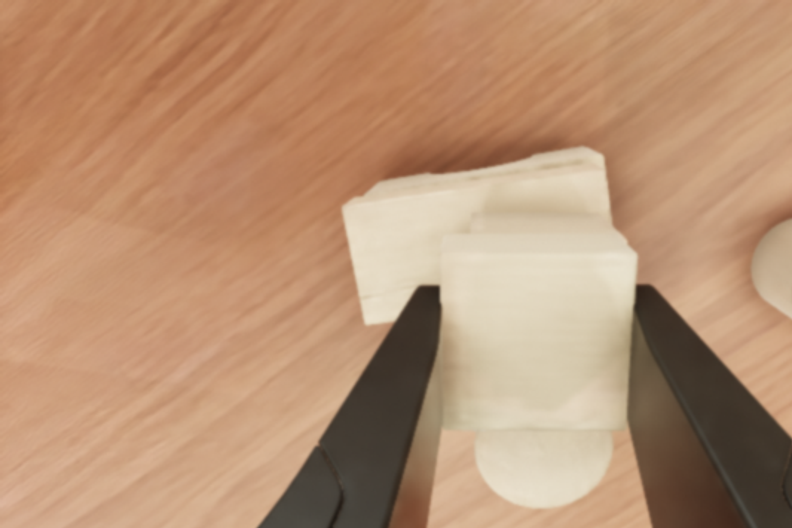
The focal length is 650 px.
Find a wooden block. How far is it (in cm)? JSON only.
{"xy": [556, 304], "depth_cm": 9.7}
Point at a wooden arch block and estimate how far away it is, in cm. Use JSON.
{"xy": [532, 161], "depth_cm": 17.0}
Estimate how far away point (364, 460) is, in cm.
7.2
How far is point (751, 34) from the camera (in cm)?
17.9
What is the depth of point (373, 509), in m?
0.07
